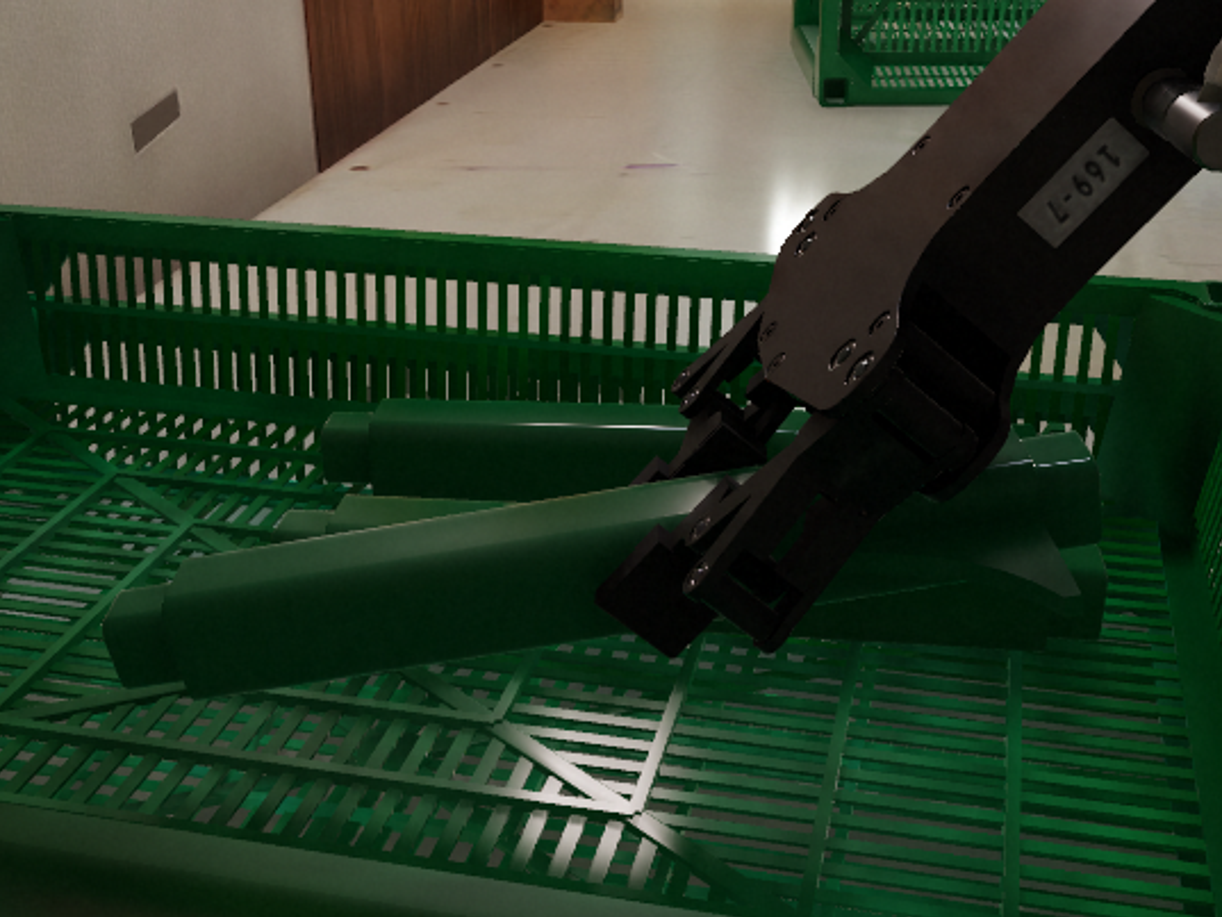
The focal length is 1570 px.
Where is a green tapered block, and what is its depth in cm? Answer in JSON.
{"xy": [344, 595], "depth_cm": 29.0}
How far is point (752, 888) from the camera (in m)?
0.280
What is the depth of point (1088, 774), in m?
0.360
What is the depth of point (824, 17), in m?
1.000
